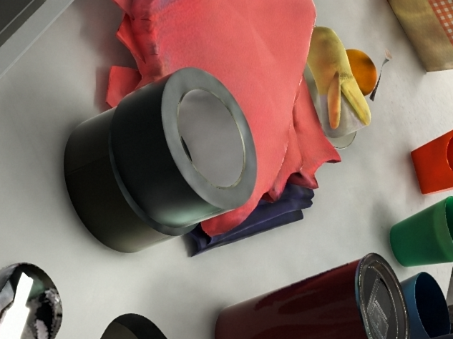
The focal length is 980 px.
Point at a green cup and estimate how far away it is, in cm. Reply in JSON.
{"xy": [436, 234], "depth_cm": 112.3}
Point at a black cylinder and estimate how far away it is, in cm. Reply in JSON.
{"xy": [219, 176], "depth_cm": 77.2}
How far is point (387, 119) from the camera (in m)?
1.271
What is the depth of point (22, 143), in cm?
72.0
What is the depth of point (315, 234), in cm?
103.2
